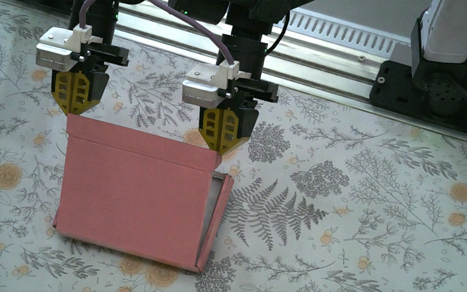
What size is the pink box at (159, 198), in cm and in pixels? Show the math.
Real span: about 20.8 cm
Opposite edges: (63, 174), (222, 215)
Span in the image = sqrt((222 - 63)^2 + (215 - 174)^2) = 164 px
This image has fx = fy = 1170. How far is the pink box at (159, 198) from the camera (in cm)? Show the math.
Distance from the camera = focal length * real span / span in the image = 1170 * 20.8 / 164 = 148.4 cm
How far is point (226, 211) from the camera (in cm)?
152.2
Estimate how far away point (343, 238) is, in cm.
148.8
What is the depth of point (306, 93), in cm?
160.4
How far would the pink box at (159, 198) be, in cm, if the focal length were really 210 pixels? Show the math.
Distance from the camera = focal length * real span / span in the image = 210 * 20.8 / 164 = 26.6 cm
